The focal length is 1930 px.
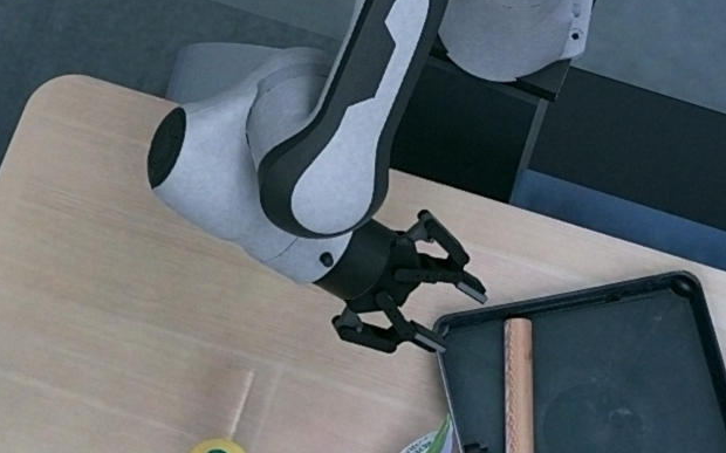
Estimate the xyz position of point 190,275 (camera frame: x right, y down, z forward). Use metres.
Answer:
(-0.178, 0.051, 1.989)

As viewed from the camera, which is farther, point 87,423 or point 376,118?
point 87,423

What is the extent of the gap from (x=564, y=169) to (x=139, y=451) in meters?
1.030

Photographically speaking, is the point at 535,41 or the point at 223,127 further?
the point at 535,41

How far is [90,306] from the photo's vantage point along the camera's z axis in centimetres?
197.3

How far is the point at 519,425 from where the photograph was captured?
191.5cm

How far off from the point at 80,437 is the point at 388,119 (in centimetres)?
62.4

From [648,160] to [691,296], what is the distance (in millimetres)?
806

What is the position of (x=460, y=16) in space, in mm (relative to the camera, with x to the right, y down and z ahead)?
(101, -218, 2010)

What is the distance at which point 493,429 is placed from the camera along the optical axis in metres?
1.941

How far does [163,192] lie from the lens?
5.117 ft

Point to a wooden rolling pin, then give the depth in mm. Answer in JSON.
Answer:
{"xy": [513, 340], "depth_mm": 1946}

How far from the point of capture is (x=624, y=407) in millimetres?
1955

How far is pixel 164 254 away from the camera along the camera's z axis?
199.6 centimetres

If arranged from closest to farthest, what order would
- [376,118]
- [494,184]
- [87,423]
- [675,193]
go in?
[376,118] < [87,423] < [494,184] < [675,193]

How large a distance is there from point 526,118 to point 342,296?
1.704 feet

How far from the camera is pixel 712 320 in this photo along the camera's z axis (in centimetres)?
199.6

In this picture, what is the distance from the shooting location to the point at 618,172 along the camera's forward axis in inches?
108.85
